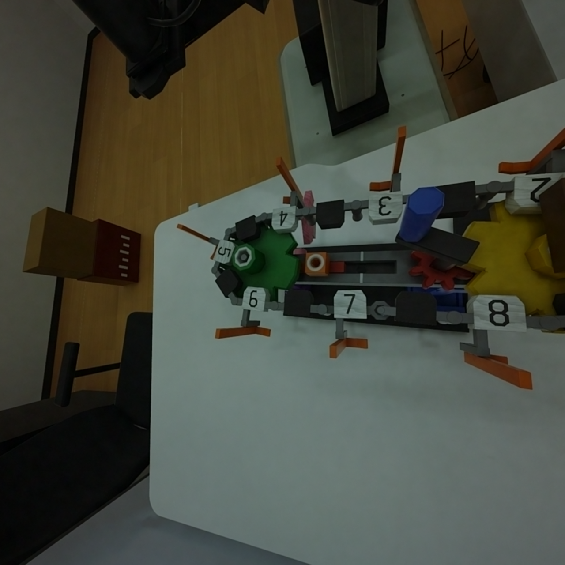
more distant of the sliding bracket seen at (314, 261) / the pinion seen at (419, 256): The sliding bracket.
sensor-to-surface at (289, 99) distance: 834 millimeters.
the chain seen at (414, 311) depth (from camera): 132 millimeters.
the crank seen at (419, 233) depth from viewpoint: 112 millimeters.
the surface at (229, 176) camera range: 1440 millimeters.
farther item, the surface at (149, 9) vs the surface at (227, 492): The surface at (227, 492).
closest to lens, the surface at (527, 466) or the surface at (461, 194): The surface at (461, 194).
